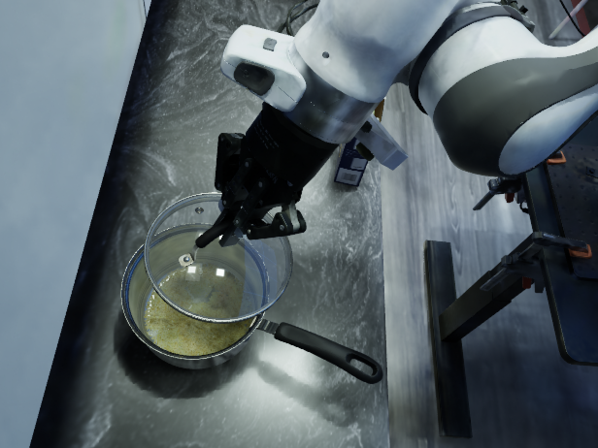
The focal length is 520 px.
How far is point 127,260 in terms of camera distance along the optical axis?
2.417ft

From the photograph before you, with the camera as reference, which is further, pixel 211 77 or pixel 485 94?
pixel 211 77

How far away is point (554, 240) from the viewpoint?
91.7 cm

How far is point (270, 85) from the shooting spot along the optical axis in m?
0.407

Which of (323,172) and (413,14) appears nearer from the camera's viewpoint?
(413,14)

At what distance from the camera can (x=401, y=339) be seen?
1654 mm

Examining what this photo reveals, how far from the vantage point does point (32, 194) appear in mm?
187

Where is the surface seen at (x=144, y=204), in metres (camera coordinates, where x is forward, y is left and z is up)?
(0.783, 0.232, 0.030)

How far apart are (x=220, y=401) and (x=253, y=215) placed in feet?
0.921

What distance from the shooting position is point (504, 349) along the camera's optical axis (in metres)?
1.686

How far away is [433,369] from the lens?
1.622 meters

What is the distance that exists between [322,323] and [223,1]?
0.664m

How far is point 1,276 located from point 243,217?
350mm

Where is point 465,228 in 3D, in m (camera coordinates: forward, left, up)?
(1.890, -0.601, -0.016)

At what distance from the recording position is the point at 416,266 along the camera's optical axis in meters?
1.789

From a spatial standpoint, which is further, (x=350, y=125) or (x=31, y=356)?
(x=350, y=125)

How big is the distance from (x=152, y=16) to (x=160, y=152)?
1.025 ft
